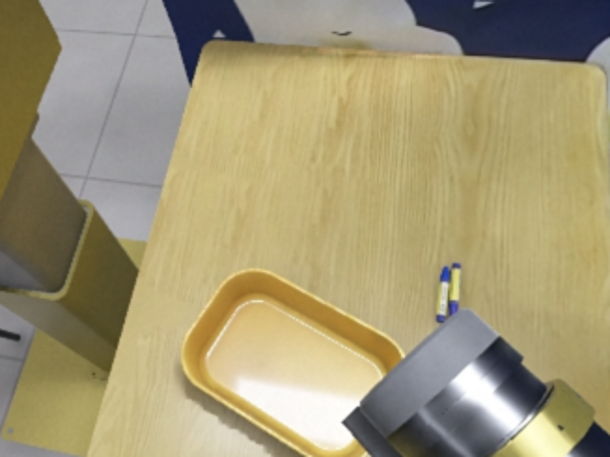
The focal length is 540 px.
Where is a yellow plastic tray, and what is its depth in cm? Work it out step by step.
Pixel: (243, 349)
Edges: (258, 426), (328, 302)
Span in the image = √((328 - 258)² + (426 - 302)²) = 142 px
Real span ≈ 16.4 cm
Distance from the camera = focal length × real span / span in the image = 540 × 16.4 / 142 = 62.4 cm
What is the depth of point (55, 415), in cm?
114.8
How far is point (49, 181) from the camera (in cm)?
60.5
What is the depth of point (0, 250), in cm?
55.5
